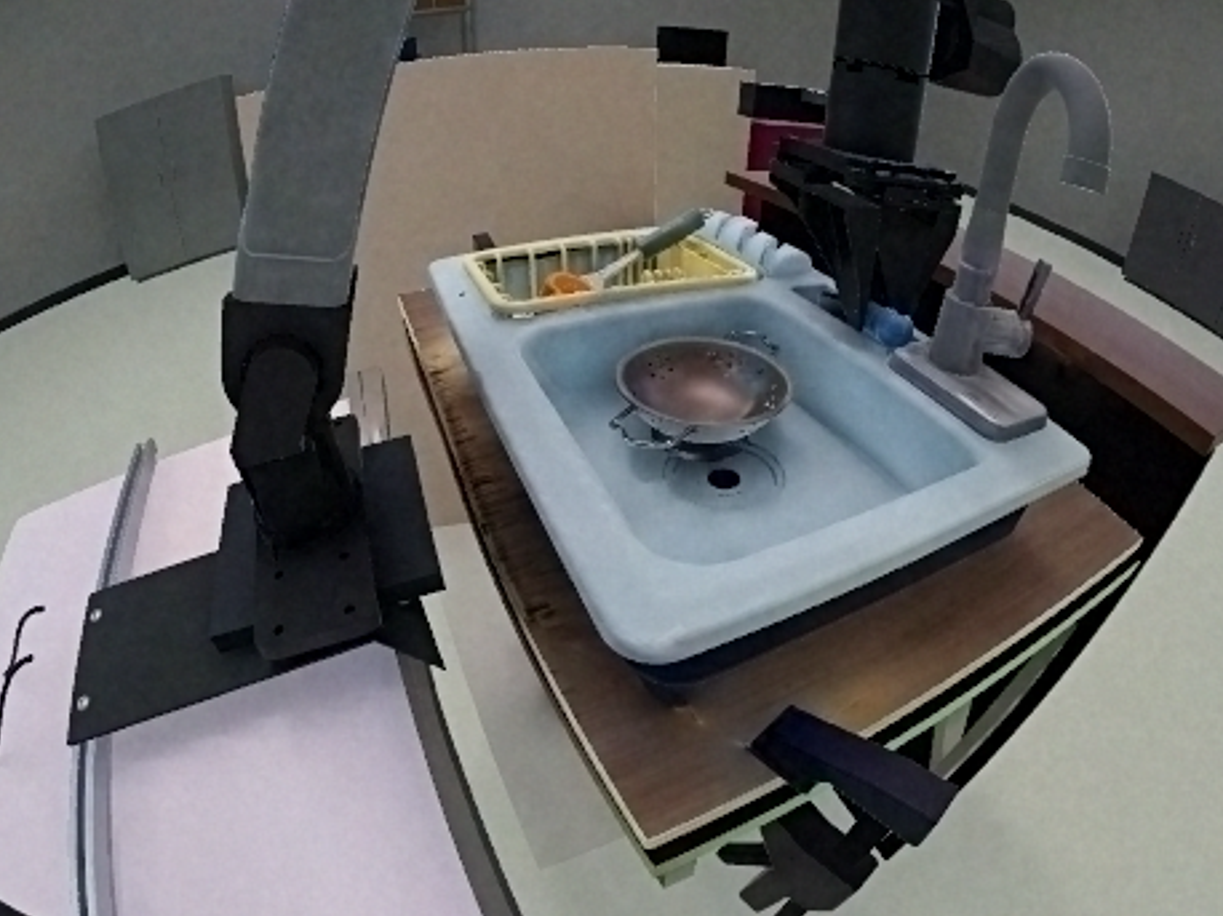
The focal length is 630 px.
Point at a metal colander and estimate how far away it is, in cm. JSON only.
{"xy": [695, 401], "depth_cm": 38.0}
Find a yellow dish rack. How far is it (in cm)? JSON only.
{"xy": [714, 268], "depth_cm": 41.5}
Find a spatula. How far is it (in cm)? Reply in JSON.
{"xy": [695, 217], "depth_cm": 44.9}
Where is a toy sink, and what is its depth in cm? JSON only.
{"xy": [866, 498], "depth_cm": 33.7}
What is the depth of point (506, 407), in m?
0.278
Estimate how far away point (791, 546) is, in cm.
22.1
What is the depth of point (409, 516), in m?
0.347
